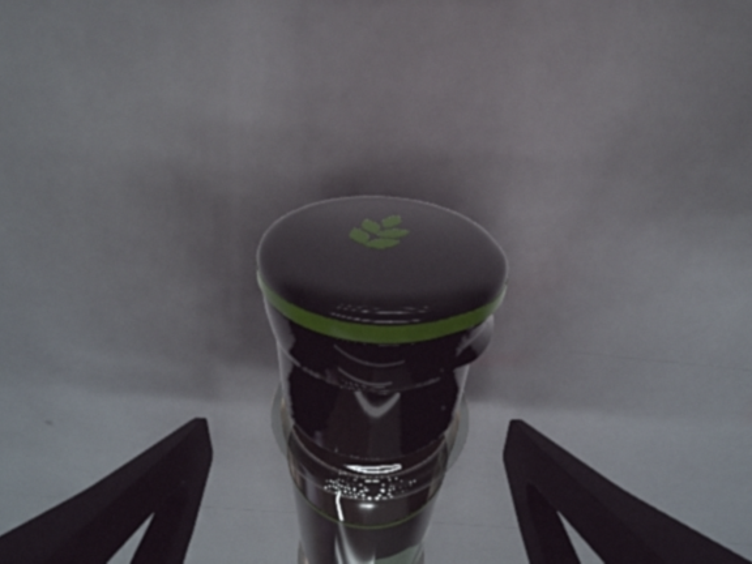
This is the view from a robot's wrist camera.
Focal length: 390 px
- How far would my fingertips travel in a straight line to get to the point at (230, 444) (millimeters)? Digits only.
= 51
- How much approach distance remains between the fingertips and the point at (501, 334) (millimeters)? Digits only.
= 10
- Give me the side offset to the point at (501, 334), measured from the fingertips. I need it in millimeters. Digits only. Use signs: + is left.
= -38
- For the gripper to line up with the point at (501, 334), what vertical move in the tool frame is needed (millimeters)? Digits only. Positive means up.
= 25
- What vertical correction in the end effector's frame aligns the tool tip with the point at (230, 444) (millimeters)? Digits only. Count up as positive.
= -21
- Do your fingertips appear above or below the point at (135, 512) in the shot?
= above
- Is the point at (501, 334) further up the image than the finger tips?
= yes
